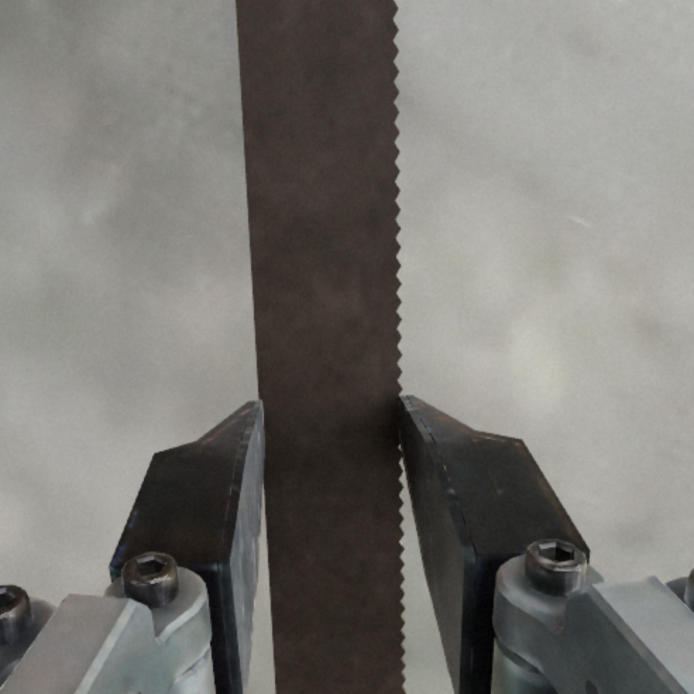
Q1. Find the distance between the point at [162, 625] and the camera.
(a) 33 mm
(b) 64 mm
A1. b

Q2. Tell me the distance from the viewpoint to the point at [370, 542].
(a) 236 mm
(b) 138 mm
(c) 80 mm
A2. b

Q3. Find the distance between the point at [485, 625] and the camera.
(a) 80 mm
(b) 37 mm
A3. a

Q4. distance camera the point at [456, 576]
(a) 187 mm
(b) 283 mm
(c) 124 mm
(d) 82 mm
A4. d

